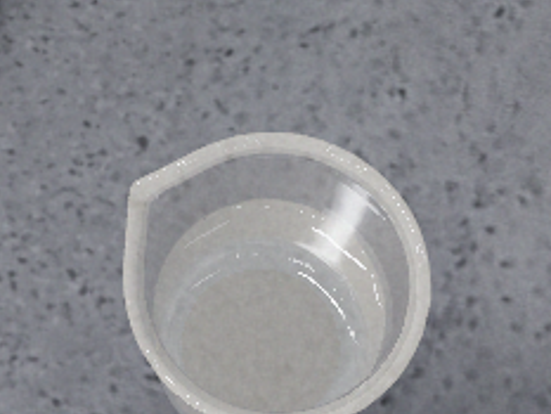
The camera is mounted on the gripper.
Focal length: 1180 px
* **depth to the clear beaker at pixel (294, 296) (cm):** 21.7
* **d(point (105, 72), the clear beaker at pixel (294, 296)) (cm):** 7.7
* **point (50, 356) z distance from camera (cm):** 24.3
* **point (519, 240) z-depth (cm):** 25.6
